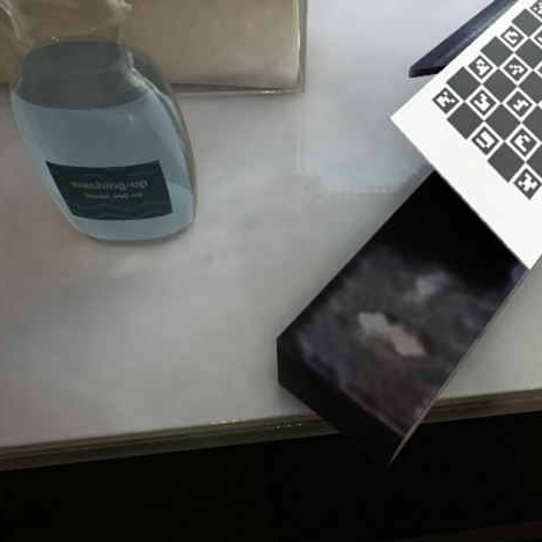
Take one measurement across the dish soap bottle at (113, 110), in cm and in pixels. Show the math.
Real size ≈ 8.5 cm
Endpoints: (19, 137), (174, 94)
Size in the image = sqrt((174 - 19)^2 + (137 - 94)^2) = 161 px
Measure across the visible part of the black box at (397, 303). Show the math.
Real size ≈ 8.4 cm
Endpoints: (345, 265), (468, 355)
Size in the image = sqrt((468 - 345)^2 + (355 - 265)^2) = 152 px
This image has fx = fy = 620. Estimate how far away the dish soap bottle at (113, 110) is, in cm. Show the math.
Distance = focal length * real size / size in the image = 620 * 8.5 / 161 = 32.7 cm
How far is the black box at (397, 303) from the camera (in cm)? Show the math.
Distance = focal length * real size / size in the image = 620 * 8.4 / 152 = 34.3 cm
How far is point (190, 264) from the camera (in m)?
0.419
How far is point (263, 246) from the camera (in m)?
0.431
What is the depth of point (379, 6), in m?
0.573
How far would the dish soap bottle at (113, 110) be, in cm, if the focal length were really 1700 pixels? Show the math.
Distance = focal length * real size / size in the image = 1700 * 8.5 / 161 = 89.8 cm
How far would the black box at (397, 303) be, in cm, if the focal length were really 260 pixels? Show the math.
Distance = focal length * real size / size in the image = 260 * 8.4 / 152 = 14.4 cm
